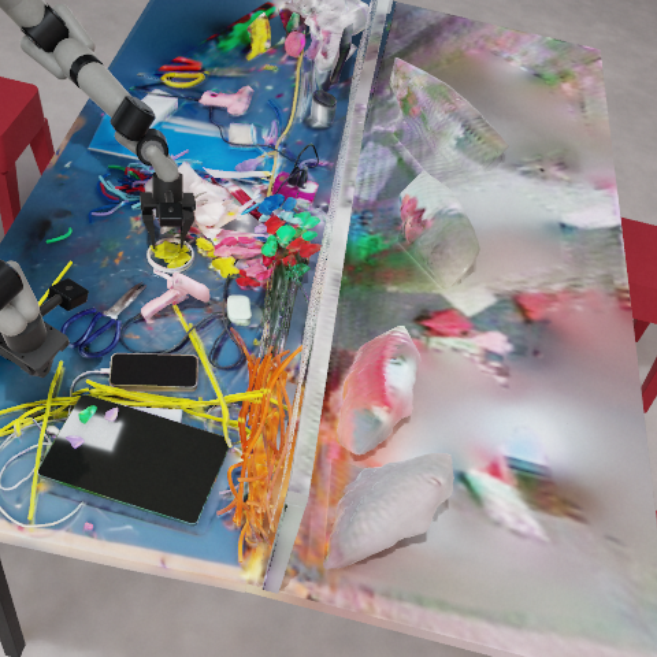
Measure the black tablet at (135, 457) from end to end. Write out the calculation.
Physical span ≈ 25.6 cm
Edge pixels: (58, 433), (214, 483)
Span in the image = √((214 - 58)² + (483 - 433)²) = 164 px
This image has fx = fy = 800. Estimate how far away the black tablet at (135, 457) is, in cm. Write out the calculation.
Depth = focal length · physical span / span in the image = 800 · 25.6 / 164 = 124.9 cm
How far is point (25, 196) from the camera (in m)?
2.875
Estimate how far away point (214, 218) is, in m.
1.557
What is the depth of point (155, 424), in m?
1.282
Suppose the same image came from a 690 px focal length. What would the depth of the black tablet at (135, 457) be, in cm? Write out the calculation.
Depth = focal length · physical span / span in the image = 690 · 25.6 / 164 = 107.7 cm
